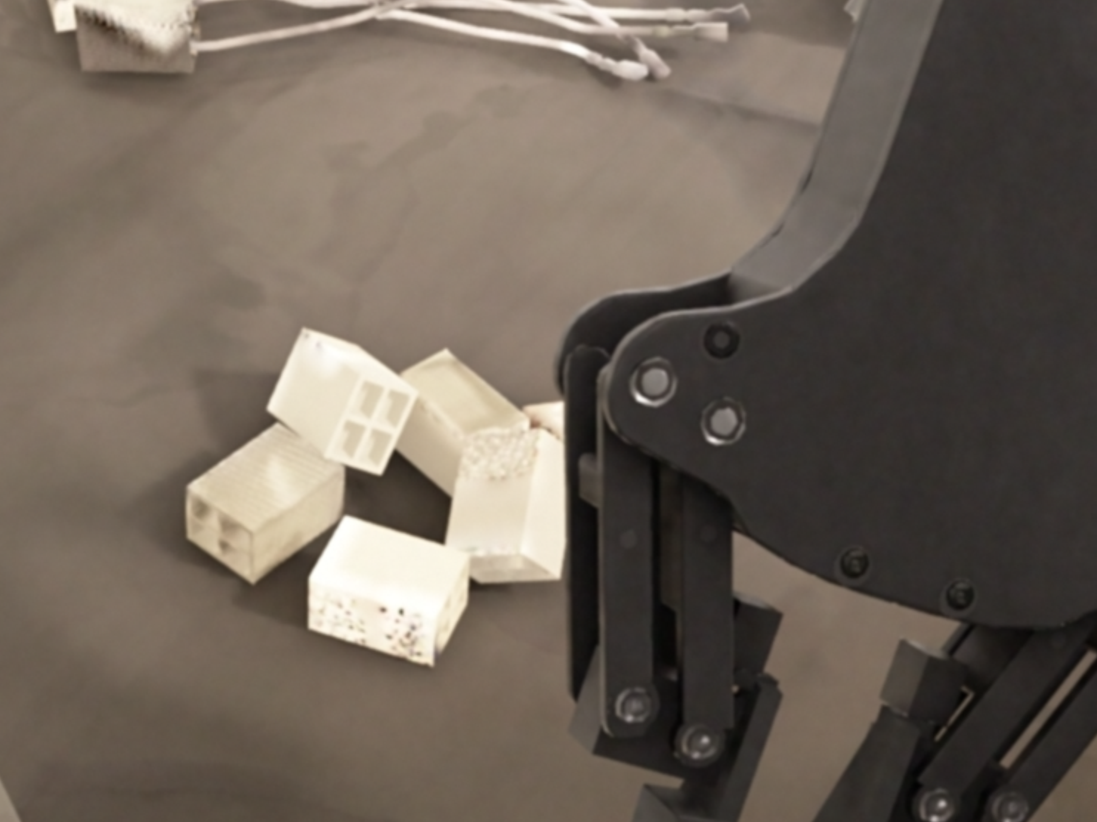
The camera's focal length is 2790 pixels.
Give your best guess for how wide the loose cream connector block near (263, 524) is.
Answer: approx. 2.8 cm
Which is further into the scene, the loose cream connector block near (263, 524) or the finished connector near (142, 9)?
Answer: the finished connector
